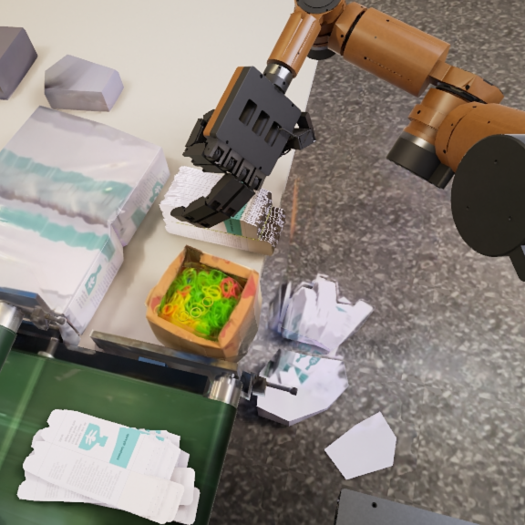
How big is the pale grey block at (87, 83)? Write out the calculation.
Physical size ≈ 18.2 cm
Opposite edges: (44, 80), (123, 86)
Apparent size = √((123 − 44)² + (86 − 80)²) = 79 px
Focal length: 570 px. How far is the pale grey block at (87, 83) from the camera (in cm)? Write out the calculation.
Distance = focal length × physical size / apparent size = 570 × 18.2 / 79 = 131.3 cm
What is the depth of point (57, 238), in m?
1.029
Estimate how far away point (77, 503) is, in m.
0.812
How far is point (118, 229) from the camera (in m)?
1.063
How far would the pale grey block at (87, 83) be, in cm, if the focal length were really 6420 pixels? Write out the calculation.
Distance = focal length × physical size / apparent size = 6420 × 18.2 / 79 = 1479.0 cm
